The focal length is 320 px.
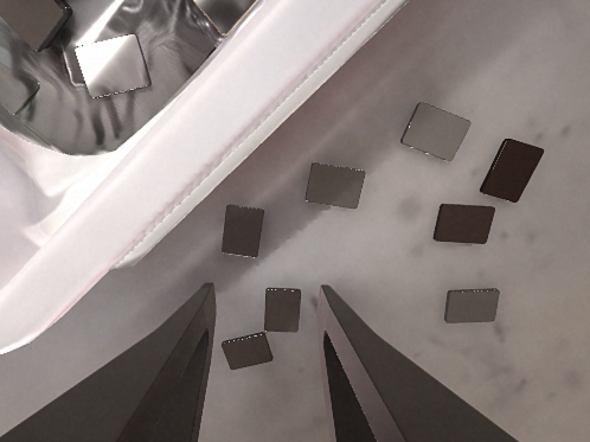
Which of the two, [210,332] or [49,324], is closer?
[49,324]

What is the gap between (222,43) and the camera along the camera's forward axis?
95mm

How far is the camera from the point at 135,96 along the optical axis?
94 mm

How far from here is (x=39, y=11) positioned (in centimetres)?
8.2

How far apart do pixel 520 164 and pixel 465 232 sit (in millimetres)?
27

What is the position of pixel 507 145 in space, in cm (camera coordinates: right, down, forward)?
(6.8, -2.4, 11.4)

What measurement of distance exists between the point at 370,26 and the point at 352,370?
64 millimetres

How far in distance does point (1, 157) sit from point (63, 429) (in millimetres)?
92

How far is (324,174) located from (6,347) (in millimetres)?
95

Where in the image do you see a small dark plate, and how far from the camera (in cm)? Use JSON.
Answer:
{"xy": [279, 308], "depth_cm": 12.3}

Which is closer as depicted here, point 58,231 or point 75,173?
point 58,231

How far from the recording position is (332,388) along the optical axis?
0.091 metres

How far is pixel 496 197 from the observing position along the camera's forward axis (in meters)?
0.118

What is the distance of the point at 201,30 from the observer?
0.303ft

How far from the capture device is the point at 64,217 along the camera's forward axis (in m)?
0.087

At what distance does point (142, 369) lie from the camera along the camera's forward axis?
0.186 feet

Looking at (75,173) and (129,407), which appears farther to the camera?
(75,173)

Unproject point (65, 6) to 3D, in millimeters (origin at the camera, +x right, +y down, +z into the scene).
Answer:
(-60, -56, 83)
